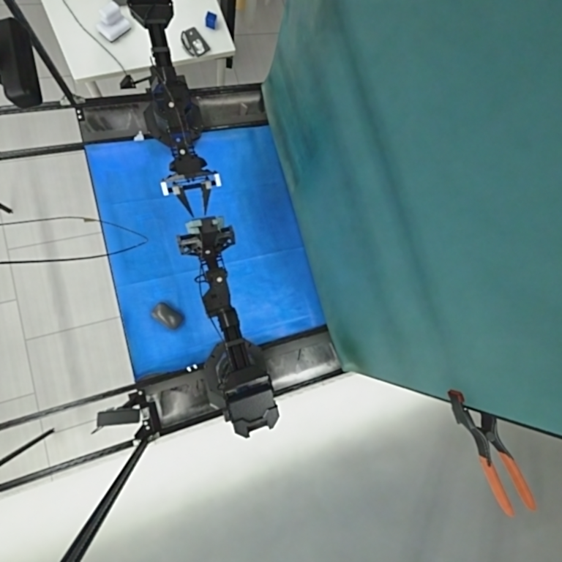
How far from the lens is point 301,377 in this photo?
113.2 cm

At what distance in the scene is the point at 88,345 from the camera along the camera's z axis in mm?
1652

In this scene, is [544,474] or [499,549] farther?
[544,474]

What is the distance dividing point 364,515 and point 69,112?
2401mm

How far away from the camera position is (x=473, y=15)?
42.2 centimetres

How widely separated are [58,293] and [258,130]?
137.9 cm

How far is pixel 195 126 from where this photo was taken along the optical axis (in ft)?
3.751

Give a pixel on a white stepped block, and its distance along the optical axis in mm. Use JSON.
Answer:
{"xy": [111, 14], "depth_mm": 1134}

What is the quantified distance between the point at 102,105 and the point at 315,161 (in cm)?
83.0

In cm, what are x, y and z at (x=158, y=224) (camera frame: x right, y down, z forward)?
(-44.5, -20.6, 110.6)

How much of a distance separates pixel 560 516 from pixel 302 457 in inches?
27.20

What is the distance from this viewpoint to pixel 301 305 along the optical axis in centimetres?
117.1

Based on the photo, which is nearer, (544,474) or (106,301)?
(544,474)

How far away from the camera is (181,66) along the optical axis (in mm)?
2007

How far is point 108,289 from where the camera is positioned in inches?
67.52

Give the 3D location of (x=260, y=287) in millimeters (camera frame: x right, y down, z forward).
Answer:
(-79, 26, 1148)

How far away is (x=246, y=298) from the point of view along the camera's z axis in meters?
1.132

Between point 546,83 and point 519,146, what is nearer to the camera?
point 546,83

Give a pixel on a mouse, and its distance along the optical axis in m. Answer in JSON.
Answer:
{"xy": [166, 313], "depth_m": 1.030}
